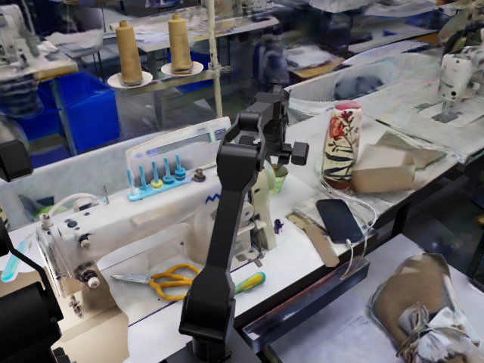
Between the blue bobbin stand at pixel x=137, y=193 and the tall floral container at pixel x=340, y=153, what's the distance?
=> Somewhere around 562 mm.
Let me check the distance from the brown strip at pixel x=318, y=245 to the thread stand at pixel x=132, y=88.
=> About 596 mm apart.
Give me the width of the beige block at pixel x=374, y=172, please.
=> Roughly 174 mm.
